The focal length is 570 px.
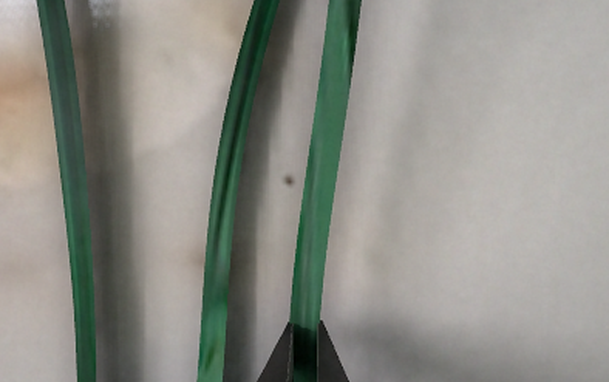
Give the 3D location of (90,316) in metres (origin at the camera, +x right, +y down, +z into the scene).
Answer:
(-0.054, 0.032, 0.147)

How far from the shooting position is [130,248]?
15.3 centimetres

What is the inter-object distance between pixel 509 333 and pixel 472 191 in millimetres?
39

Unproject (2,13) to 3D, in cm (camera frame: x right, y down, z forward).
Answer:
(-7.9, -4.6, 14.9)

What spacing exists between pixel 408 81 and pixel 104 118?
0.08m

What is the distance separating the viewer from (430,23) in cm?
14.6

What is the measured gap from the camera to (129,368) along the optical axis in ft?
0.51

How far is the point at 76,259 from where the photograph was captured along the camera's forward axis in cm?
14.9

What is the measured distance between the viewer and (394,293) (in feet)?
0.50

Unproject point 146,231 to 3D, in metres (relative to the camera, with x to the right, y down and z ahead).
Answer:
(-0.042, 0.011, 0.152)

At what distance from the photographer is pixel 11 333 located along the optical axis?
0.15 meters

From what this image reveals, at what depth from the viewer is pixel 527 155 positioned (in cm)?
14.7

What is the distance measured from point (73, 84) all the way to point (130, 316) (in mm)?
62

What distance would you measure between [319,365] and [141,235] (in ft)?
0.20

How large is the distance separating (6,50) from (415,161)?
0.11 metres

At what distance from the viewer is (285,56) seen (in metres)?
0.15

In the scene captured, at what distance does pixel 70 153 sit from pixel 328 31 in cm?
7.2

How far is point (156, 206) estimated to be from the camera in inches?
5.97
